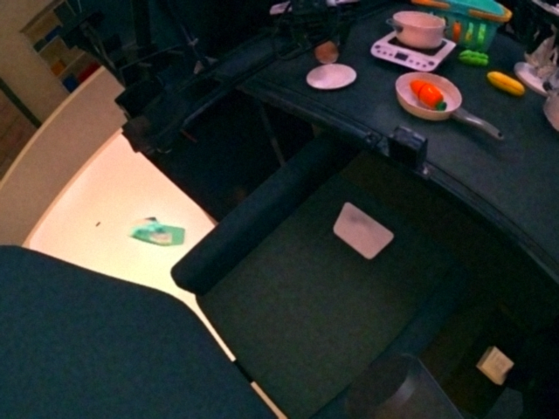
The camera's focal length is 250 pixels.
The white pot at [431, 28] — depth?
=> I'd estimate 34.5 cm.
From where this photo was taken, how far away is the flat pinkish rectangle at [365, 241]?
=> Roughly 49.9 cm from the viewpoint.
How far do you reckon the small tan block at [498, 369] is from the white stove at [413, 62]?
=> I'd say 68.4 cm.
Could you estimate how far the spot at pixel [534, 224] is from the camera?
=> Approximately 21.6 cm.
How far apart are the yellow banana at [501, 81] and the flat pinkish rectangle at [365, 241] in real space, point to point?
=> The distance is about 44.9 cm.
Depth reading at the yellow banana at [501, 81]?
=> That's 31.8 cm.
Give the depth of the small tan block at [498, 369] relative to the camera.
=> Approximately 33.1 cm.
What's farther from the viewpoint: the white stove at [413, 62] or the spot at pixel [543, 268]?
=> It's the white stove at [413, 62].
